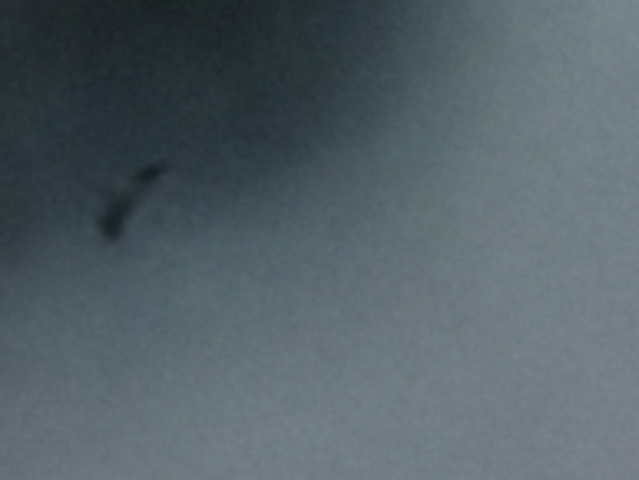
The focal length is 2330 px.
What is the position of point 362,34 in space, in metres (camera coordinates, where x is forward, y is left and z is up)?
(0.365, -0.007, 0.032)

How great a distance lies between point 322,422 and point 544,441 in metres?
0.031

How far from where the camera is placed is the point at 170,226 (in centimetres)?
34.7

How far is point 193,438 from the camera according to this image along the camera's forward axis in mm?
330

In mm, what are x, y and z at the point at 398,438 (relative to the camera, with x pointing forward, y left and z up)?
(330, -11, -28)

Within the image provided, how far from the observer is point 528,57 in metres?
0.363

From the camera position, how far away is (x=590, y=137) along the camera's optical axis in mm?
356

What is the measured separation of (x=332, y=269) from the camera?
0.344m

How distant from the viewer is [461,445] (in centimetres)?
33.0

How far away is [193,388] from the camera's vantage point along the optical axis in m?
0.334

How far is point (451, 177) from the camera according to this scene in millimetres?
352

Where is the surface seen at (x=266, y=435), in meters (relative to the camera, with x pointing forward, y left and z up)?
(0.330, 0.008, -0.028)

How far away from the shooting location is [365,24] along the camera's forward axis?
366 millimetres

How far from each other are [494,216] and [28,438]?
7.7 centimetres
